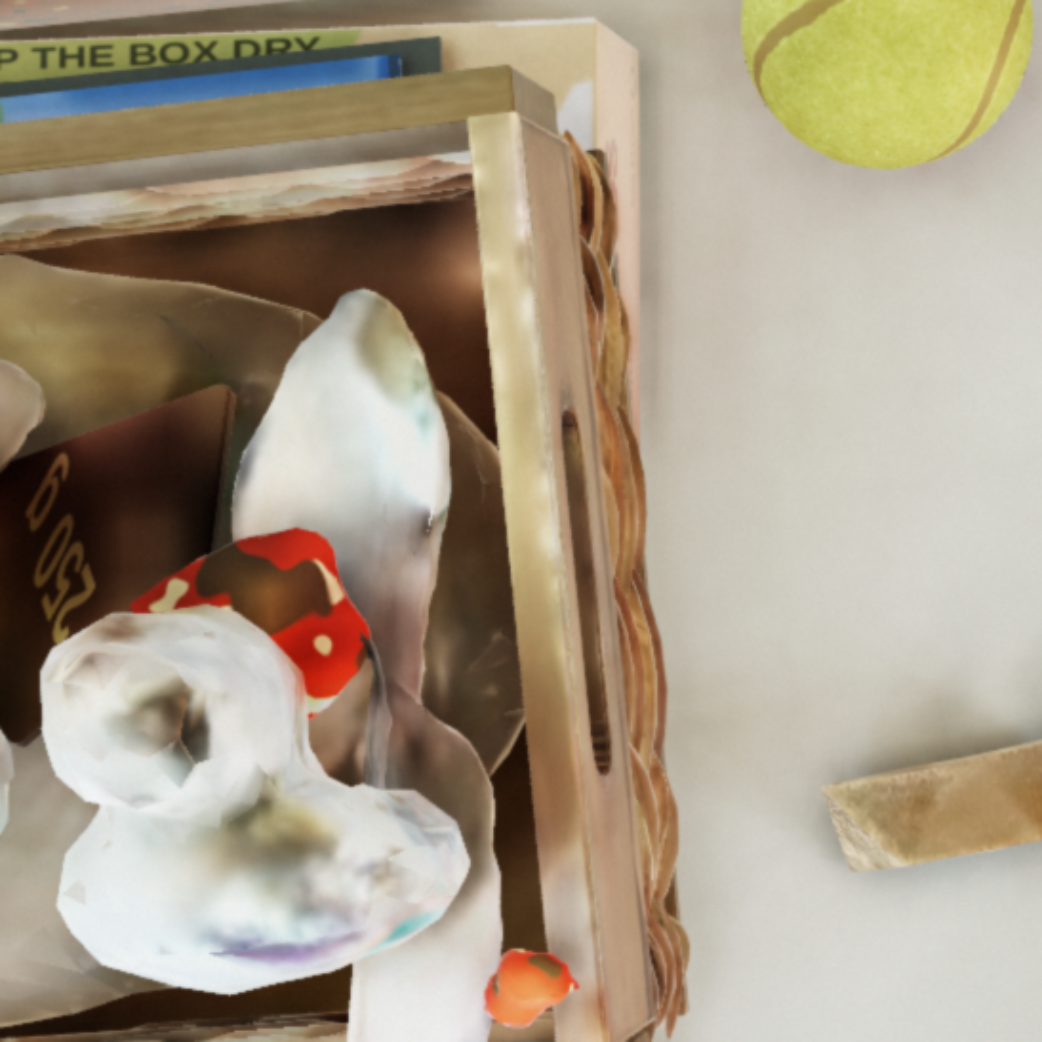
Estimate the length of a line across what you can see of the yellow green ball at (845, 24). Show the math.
Physical span ≈ 6.3 cm
Opposite edges: (741, 24), (1033, 24)
Span in the image = 1033 − 741 = 292 px
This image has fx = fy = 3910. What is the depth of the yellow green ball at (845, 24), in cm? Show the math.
Distance = focal length × physical span / span in the image = 3910 × 6.3 / 292 = 84.4 cm
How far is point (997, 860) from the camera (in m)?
0.89
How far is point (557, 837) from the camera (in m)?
0.72
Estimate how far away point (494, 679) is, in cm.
78.8
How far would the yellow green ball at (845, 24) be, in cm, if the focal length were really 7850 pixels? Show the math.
Distance = focal length × physical span / span in the image = 7850 × 6.3 / 292 = 169.4 cm
